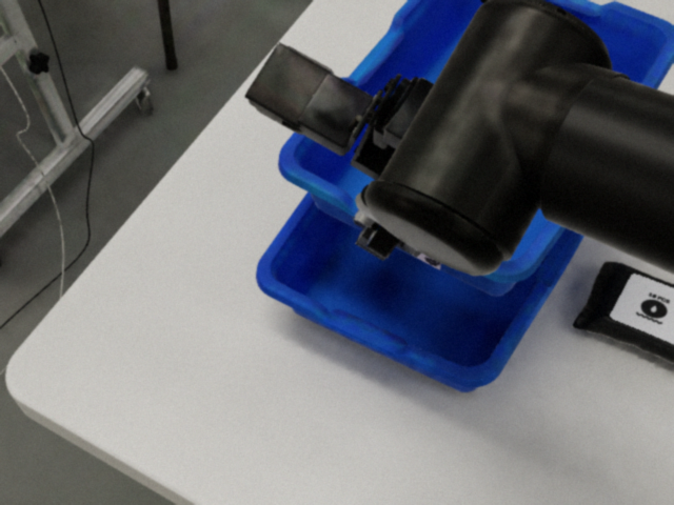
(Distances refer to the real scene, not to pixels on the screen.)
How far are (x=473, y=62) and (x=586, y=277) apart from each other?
1.761 feet

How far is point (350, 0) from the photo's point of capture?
122.3cm

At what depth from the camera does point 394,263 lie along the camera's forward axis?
39.48 inches

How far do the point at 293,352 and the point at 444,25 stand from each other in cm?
34.9

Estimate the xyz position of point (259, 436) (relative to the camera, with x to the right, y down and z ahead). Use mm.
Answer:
(-69, 163, 913)

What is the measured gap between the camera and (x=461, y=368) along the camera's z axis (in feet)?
2.775

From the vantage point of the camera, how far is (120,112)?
82.03 inches

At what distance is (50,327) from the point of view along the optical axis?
995 millimetres

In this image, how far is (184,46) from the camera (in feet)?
7.491

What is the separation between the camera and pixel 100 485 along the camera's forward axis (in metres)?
1.714

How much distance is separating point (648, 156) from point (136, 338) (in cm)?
64.6

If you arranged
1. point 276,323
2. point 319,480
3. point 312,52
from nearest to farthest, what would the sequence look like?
point 319,480
point 276,323
point 312,52

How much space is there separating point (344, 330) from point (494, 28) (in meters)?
0.442

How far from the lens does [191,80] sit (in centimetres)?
222.4

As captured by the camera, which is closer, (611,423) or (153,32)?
(611,423)

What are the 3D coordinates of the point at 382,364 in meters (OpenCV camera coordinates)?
(0.042, 0.103, 0.944)

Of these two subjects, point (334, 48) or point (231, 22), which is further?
point (231, 22)

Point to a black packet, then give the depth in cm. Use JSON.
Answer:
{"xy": [615, 308], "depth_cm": 92.2}
